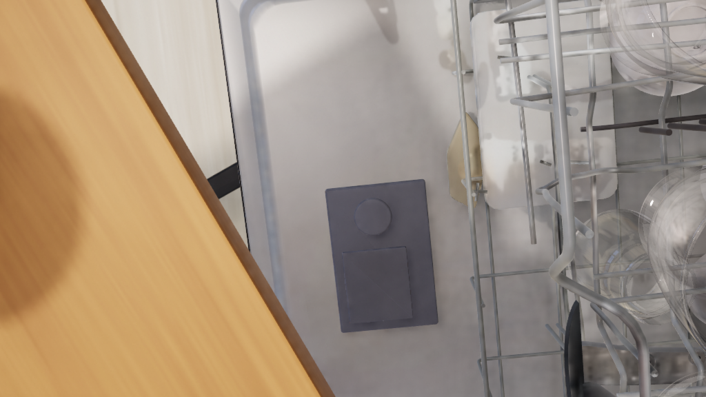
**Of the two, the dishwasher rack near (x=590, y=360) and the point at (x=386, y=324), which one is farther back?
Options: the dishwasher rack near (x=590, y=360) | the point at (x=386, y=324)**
the point at (x=386, y=324)

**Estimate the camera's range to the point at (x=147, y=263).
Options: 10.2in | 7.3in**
10.2in

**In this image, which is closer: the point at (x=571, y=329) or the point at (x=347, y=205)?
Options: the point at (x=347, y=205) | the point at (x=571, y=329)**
the point at (x=571, y=329)

